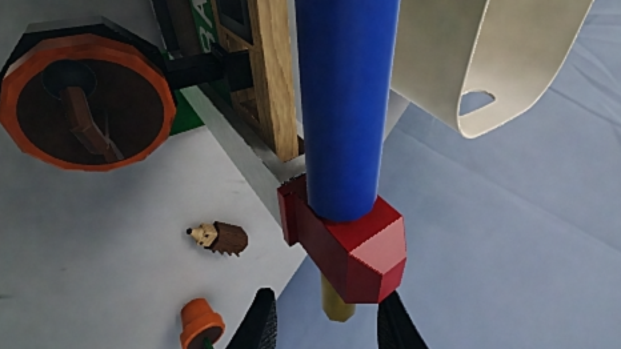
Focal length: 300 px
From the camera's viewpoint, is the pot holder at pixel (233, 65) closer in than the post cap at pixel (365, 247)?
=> no
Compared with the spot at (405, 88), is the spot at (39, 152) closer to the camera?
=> yes
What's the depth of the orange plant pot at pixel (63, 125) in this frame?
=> ~99 mm
